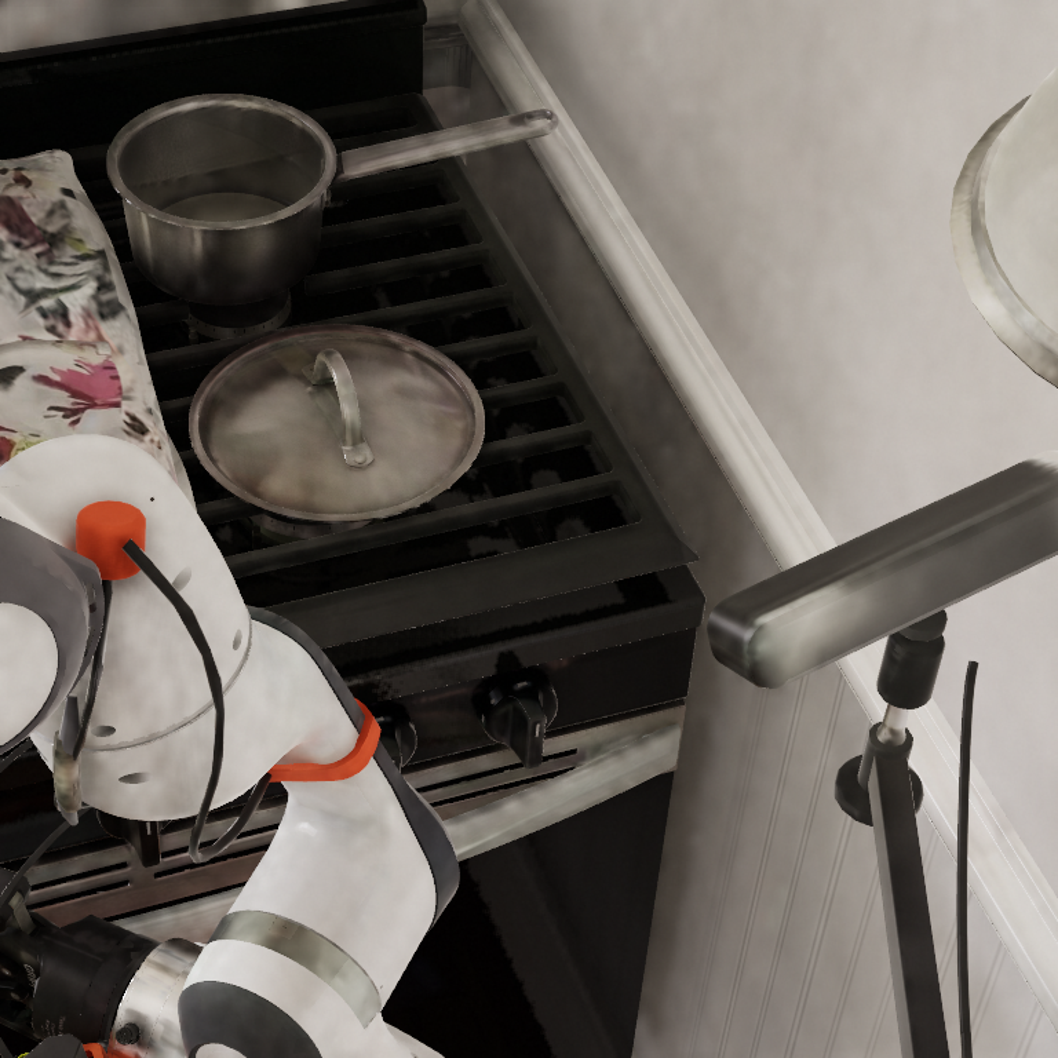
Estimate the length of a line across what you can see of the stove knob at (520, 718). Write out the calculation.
Real size ≈ 5.1 cm
Endpoints: (500, 742), (551, 684)
Size in pixels = √((551 − 500)² + (742 − 684)²) = 77 px
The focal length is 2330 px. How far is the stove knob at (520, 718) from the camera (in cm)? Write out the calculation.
Distance from the camera = focal length × real size / size in pixels = 2330 × 5.1 / 77 = 154.3 cm
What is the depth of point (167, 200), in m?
1.68
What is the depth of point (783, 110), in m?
1.44
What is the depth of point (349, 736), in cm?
116.1
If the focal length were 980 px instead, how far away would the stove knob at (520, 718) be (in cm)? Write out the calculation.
Distance from the camera = focal length × real size / size in pixels = 980 × 5.1 / 77 = 64.9 cm
